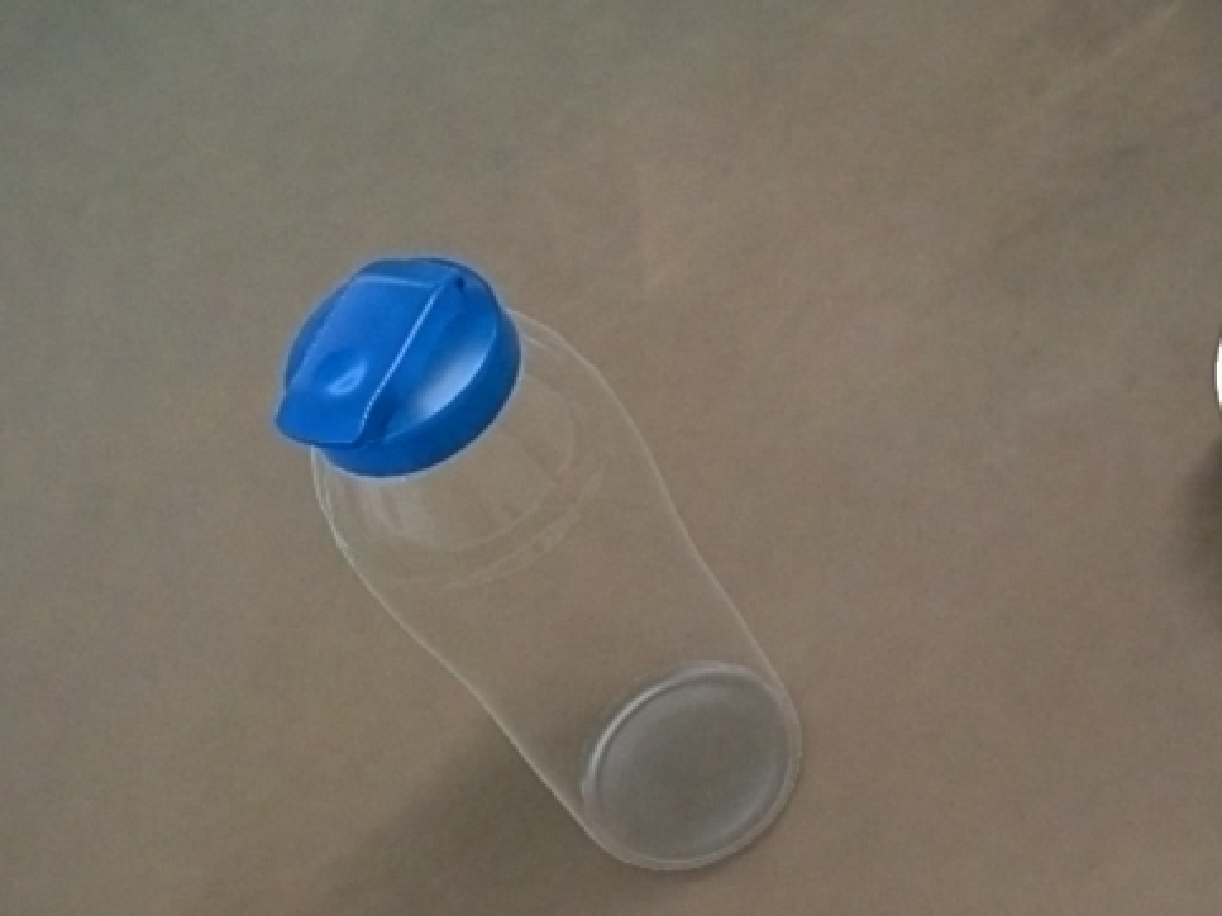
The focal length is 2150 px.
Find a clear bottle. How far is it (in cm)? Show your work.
Location: (580, 643)
Edges: (468, 688), (688, 534)
Size in the image = sqrt((688 - 468)^2 + (688 - 534)^2) = 269 px
Actual size: about 8.1 cm
Distance = focal length * actual size / size in the image = 2150 * 8.1 / 269 = 64.7 cm
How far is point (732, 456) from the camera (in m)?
0.84
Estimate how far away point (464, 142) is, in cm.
96.4
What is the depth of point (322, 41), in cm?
102.6
